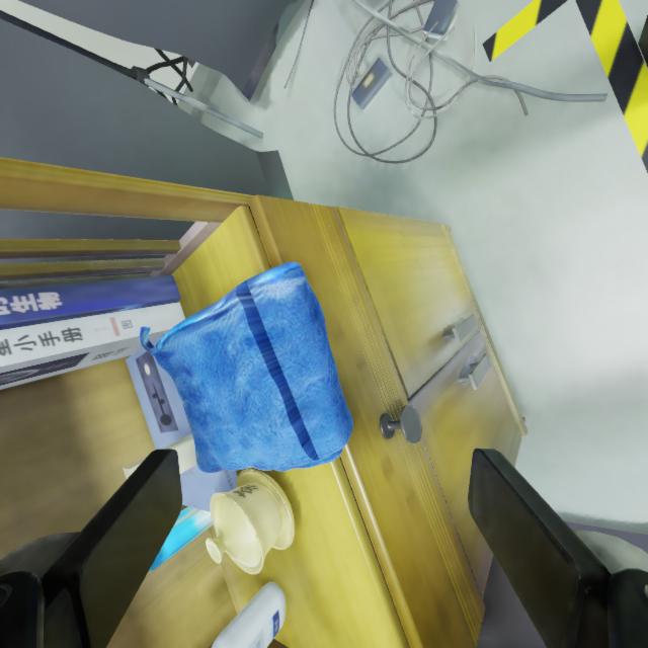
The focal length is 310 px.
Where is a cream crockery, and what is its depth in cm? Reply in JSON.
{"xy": [248, 554], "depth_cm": 32.0}
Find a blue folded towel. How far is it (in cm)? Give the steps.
Position in the image: (247, 411)
Endpoints: (219, 299), (296, 468)
Size in the image = √((296 − 219)² + (468 − 299)²) = 186 px
Physical size ≈ 15.8 cm
Depth = focal length × physical size / size in the image = 310 × 15.8 / 186 = 26.3 cm
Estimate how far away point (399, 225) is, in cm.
57.6
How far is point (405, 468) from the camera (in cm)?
36.6
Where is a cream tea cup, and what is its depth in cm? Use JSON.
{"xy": [265, 500], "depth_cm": 34.6}
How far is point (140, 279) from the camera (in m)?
0.402
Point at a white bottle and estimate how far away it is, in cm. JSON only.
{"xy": [261, 609], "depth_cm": 39.6}
